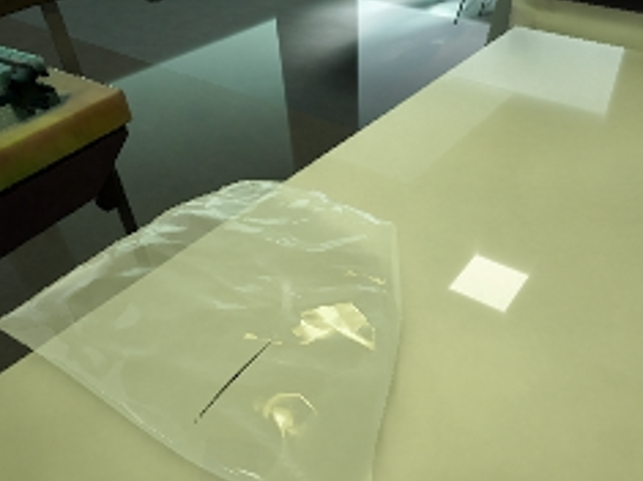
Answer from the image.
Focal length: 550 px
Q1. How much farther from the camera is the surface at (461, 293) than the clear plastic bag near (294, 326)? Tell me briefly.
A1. 5.1 centimetres behind.

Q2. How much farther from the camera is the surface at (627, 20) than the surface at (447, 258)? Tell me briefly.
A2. 26.6 centimetres behind.

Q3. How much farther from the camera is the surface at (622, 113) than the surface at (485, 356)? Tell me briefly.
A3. 18.3 centimetres behind.

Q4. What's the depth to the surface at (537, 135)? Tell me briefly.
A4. Somewhere near 41.2 centimetres.

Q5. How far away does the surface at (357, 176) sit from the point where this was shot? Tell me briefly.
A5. 38.1 centimetres, roughly.

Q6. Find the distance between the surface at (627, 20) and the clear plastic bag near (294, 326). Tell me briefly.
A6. Around 56.3 centimetres.

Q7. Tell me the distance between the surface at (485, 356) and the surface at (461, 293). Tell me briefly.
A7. ~4.3 centimetres

